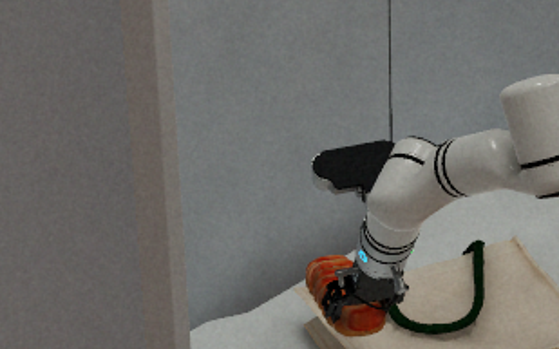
(1) Is the cream handbag at pixel x=473, y=313 nearer the camera than the surface at x=131, y=56 is?
Solution: no
(2) Distance, the cream handbag at pixel x=473, y=313 to the surface at x=71, y=114?
Solution: 0.82 meters
(3) How long would a straight line from the surface at x=131, y=56 to the surface at x=398, y=152 be?
Solution: 0.36 meters
(4) What distance is there between the surface at x=8, y=190 and the surface at x=474, y=113?
Solution: 1.11 meters
(5) How far is the surface at x=398, y=152 from where the picture was taken?
Solution: 2.11 meters
(6) Give me the range from the camera to the surface at x=8, y=190.
Solution: 2.09 meters
(7) From where the camera sits, does the surface at x=453, y=64 lie nearer than the surface at x=26, y=264?
Solution: no
